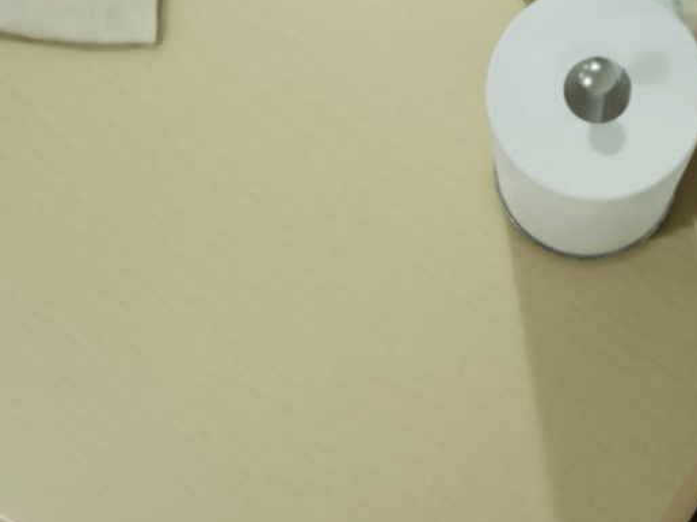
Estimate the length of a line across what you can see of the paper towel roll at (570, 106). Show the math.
Physical size ≈ 13.8 cm
Opposite edges: (488, 65), (687, 165)
Size in the image = √((687 - 488)² + (165 - 65)²) = 223 px
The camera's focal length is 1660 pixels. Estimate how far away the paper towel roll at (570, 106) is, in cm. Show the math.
Distance from the camera = focal length × physical size / size in the image = 1660 × 13.8 / 223 = 102.7 cm
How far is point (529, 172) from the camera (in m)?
1.020
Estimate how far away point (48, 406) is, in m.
1.285
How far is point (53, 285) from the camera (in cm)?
130.2
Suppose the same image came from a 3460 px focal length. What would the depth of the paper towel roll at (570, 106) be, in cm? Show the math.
Distance from the camera = focal length × physical size / size in the image = 3460 × 13.8 / 223 = 214.1 cm
